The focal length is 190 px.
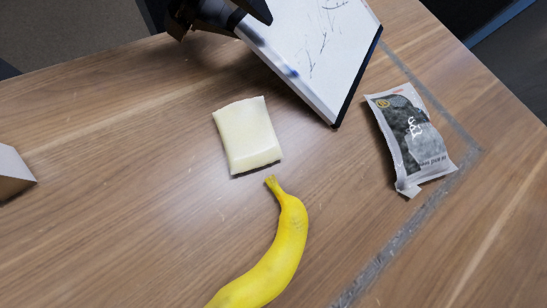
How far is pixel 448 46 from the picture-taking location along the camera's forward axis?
44.0 centimetres

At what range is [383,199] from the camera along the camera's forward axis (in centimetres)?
28.8

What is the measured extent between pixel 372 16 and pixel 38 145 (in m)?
0.565

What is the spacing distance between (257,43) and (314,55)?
0.317ft

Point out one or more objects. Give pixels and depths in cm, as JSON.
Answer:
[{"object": "yellow banana", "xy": [292, 235], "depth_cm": 21.6}, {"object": "package", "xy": [401, 122], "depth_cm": 28.7}, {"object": "pale yellow sponge", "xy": [253, 150], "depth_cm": 25.4}]

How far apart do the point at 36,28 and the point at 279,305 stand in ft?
6.567

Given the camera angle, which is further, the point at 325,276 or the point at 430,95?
the point at 430,95

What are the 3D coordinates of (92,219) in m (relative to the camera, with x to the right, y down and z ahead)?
(-0.202, 0.073, 0.214)

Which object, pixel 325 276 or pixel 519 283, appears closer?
pixel 325 276

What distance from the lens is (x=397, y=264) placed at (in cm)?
26.0

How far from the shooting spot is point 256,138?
10.24 inches

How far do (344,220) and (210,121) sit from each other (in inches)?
9.25

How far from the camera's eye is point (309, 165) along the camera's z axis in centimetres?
28.3

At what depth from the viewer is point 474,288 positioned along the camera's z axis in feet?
0.885

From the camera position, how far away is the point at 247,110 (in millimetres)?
271

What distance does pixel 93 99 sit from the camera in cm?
25.6

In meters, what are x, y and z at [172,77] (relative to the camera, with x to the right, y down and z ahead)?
(-0.152, -0.115, 0.287)

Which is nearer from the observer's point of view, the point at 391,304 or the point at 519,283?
the point at 391,304
